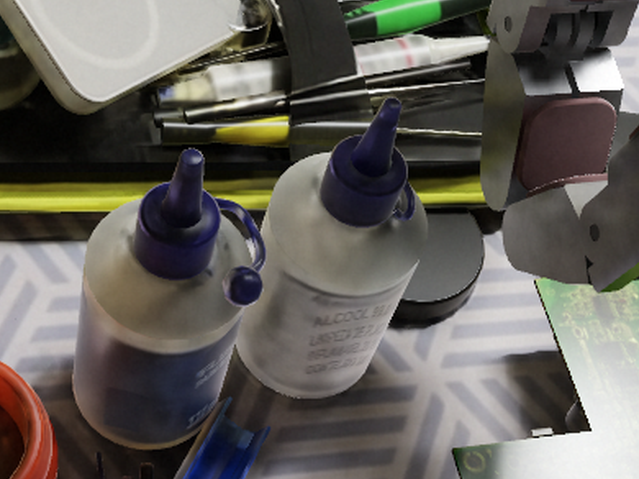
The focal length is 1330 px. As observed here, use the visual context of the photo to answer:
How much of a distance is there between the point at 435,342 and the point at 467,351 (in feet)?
0.042

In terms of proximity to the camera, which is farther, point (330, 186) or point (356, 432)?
point (356, 432)

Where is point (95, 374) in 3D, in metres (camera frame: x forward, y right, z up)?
(0.421, -0.071, -0.043)

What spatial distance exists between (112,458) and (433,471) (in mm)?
113

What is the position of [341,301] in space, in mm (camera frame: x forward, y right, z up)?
(417, 7, -19)

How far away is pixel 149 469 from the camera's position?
44.5 centimetres

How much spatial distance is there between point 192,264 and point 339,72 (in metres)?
0.164

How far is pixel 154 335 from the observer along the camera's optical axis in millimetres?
386

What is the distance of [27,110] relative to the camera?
20.38 inches

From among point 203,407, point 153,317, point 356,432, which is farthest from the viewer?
point 356,432

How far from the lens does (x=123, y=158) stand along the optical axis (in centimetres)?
51.3

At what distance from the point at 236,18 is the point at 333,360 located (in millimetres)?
165

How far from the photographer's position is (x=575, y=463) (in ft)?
1.444

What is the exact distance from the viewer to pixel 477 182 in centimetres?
51.5

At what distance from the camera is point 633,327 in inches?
18.80

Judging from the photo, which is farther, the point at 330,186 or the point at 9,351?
the point at 9,351

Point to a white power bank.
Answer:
[136,2]

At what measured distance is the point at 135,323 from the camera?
385 mm
